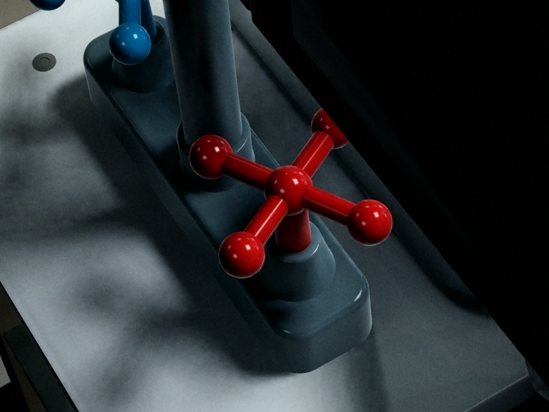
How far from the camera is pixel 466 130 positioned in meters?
0.165

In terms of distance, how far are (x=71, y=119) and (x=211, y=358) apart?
10.0cm

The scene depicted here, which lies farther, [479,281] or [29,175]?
[29,175]

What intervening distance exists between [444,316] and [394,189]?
0.276 metres

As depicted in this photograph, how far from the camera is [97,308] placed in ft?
1.552

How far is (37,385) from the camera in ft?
2.166

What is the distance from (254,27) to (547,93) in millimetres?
387

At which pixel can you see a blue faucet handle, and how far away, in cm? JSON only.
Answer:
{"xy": [140, 23], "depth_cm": 45.7}

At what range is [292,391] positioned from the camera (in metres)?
0.454

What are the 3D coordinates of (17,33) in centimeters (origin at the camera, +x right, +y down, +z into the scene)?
(-8.6, -5.7, 53.5)

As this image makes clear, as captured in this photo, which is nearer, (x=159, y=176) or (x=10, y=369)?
(x=159, y=176)

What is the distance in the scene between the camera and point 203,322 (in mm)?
468

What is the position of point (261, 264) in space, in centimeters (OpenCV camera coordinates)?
(-0.3, 1.5, 40.9)

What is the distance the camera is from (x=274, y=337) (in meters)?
0.447

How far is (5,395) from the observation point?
881 millimetres

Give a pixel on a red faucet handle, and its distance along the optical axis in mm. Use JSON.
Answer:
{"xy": [288, 198], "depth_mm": 417}

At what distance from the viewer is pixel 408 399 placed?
17.73 inches

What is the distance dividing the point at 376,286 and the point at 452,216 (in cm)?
29.3
